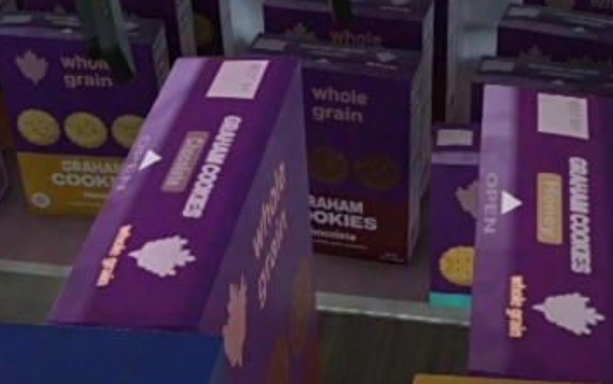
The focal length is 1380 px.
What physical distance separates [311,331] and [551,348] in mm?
184

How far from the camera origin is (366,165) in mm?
1118

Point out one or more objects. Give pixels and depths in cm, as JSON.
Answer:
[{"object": "purple box", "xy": [567, 196], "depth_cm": 42.9}]

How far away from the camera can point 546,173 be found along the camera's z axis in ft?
1.433

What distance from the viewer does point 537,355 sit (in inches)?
14.83

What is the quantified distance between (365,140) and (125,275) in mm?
713

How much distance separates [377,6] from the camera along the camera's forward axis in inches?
45.01

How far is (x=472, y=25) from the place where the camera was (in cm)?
140.4

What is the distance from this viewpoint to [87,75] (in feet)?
3.784

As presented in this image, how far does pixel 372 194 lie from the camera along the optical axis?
1.135m

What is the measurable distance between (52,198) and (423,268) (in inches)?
13.41

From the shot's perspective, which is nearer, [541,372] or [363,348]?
[541,372]

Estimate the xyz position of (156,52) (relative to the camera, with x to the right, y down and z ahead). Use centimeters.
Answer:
(-12.4, -11.4, 114.5)

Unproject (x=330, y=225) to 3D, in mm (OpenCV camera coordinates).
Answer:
(20, 28, 1167)

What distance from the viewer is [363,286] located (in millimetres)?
1155

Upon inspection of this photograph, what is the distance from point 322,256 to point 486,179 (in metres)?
0.755
